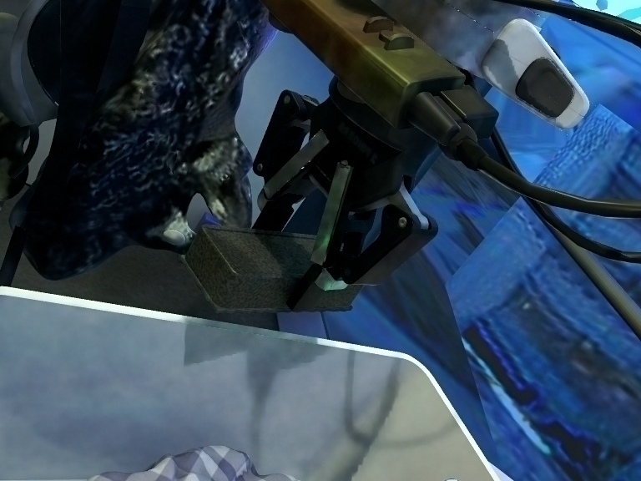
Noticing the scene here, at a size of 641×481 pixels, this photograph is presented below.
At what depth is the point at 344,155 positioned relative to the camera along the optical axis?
16.26 inches

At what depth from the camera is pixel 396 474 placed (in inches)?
22.70

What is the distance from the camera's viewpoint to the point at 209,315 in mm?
2151

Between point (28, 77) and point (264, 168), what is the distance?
0.330 m

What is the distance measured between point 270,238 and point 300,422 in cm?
19.9

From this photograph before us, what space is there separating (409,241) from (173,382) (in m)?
0.206

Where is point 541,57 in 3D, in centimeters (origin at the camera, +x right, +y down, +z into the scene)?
(11.4, -9.4, 35.4)

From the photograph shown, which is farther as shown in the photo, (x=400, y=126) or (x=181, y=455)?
(x=181, y=455)

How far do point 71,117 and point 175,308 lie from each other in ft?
4.768

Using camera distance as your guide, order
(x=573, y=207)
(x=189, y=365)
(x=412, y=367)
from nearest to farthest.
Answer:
(x=573, y=207), (x=189, y=365), (x=412, y=367)

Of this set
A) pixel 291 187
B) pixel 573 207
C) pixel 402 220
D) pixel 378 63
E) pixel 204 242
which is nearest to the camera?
pixel 573 207

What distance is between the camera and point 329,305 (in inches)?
18.66

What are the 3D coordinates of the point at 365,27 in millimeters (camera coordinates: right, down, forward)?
(19, -93, 299)

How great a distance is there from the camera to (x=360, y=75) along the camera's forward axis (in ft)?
0.961

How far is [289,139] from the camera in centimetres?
45.9

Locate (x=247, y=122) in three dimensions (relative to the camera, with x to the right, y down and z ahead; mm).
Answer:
(-227, -368, 2140)

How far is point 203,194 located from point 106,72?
20.9 centimetres

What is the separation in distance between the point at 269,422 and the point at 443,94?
14.01 inches

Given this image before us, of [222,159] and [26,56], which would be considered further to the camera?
[222,159]

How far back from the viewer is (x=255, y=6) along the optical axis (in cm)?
79.6

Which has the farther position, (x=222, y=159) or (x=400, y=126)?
(x=222, y=159)

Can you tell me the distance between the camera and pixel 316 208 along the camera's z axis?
7.737 feet

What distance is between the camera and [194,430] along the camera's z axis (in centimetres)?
52.3
